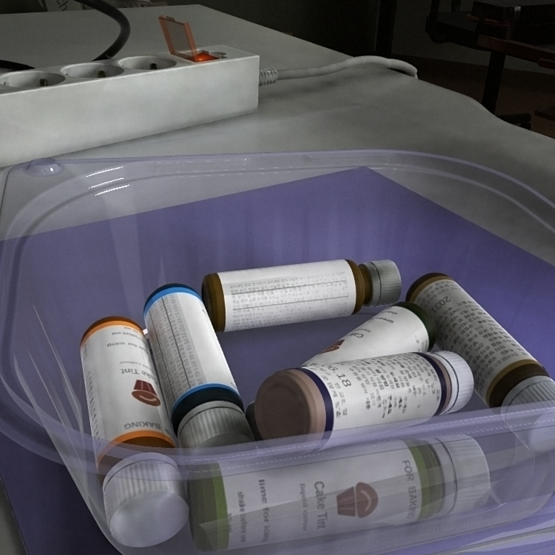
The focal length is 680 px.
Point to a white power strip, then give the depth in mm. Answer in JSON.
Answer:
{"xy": [83, 113], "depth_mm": 426}

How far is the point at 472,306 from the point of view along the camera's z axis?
245 millimetres

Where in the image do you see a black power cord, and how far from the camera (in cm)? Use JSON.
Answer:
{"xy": [121, 38], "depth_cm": 44.9}

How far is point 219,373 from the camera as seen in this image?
8.07 inches

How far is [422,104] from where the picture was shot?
57.4 cm

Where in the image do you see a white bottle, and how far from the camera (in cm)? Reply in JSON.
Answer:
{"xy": [119, 372], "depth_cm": 20.2}

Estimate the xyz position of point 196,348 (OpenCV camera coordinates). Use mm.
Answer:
(-25, 22, 213)

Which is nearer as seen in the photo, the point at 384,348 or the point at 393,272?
the point at 384,348

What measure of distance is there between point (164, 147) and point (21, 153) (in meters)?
0.090

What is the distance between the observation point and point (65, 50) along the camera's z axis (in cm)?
66.9

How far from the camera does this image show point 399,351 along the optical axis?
0.227 m

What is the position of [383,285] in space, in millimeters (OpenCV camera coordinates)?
(42, 3, 267)

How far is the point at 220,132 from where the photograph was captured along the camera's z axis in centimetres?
48.2

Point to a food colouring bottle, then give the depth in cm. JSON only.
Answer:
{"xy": [186, 379], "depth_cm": 20.2}

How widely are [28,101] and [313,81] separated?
0.959ft

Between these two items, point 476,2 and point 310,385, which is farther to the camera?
point 476,2

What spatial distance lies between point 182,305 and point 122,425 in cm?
5.9

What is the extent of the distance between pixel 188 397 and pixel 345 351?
0.175 feet

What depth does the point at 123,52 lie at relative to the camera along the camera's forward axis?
2.221ft

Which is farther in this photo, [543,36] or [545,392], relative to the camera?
[543,36]

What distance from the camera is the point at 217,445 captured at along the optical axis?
18.4cm

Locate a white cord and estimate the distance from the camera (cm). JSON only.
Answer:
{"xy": [325, 70], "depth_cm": 58.0}
